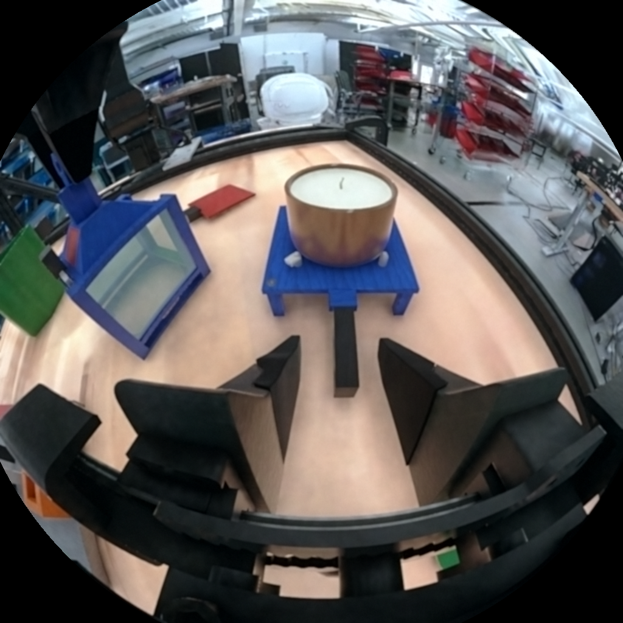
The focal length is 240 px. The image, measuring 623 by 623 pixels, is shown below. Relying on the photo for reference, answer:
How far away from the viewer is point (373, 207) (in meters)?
0.096

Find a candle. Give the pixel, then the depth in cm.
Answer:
[334,200], 10.7 cm

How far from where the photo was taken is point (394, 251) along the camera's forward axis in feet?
0.438

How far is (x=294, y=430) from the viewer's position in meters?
0.108

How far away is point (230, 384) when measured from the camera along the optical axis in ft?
0.197

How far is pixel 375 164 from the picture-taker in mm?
279

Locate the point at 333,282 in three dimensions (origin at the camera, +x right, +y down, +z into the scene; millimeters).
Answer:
(11, -15, 122)

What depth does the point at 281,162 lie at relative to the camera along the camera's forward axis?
0.958ft

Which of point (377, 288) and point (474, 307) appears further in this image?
point (474, 307)

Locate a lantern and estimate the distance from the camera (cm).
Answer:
(154, 249), 11.7 cm

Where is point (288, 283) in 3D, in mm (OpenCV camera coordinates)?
(-12, -14, 123)

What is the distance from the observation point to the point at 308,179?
123 millimetres

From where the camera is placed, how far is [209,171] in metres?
0.302

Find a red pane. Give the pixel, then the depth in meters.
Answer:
(203, 204), 0.226 meters

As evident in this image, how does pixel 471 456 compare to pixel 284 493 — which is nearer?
pixel 471 456

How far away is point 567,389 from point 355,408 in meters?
0.170

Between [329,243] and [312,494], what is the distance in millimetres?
121

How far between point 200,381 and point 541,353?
0.235 metres

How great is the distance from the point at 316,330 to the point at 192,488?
0.365ft

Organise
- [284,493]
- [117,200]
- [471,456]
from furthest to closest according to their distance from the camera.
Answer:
[117,200] → [284,493] → [471,456]
